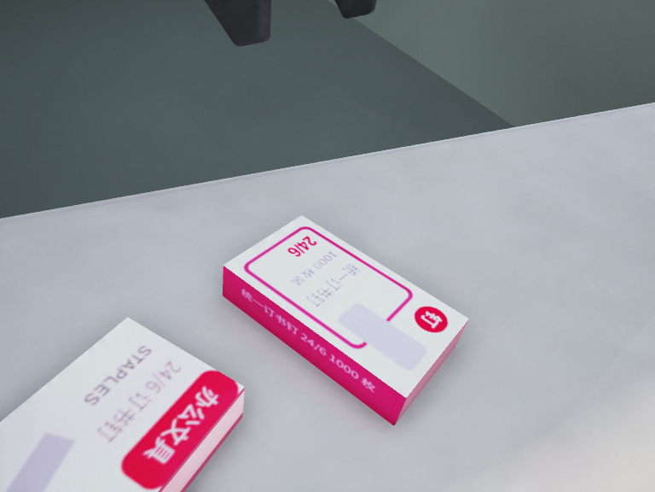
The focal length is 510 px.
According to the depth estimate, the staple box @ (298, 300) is 151 mm from the camera.
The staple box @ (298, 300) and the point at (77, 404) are 63 mm apart.
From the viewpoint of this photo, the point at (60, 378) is 119 mm away.
